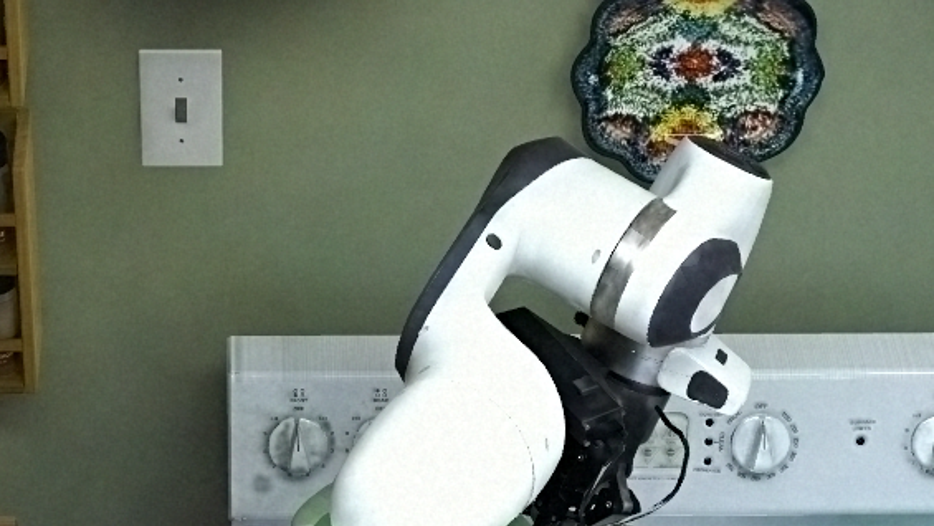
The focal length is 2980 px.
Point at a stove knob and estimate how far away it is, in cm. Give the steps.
Location: (300, 457)
Edge pixels: (269, 445), (327, 445)
Size in the image = 327 - 269 = 58 px
Physical size ≈ 5.1 cm
Depth = focal length · physical size / size in the image = 2980 · 5.1 / 58 = 262.0 cm
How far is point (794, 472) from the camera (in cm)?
264.2
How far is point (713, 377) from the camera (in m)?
2.179
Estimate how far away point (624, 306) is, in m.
2.069
